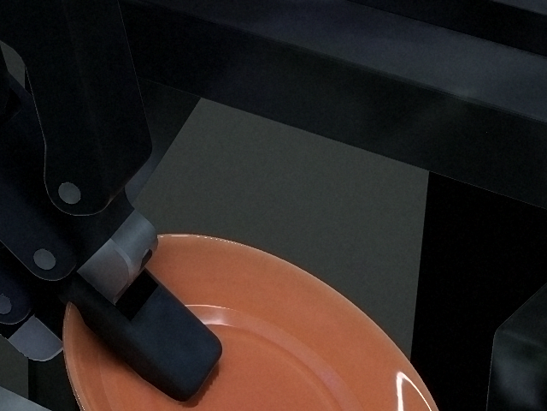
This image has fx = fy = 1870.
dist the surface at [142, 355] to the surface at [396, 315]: 148.1cm
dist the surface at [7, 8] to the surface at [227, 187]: 172.9cm
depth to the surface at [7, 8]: 37.9cm
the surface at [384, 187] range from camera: 212.8cm
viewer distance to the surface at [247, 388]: 42.9cm
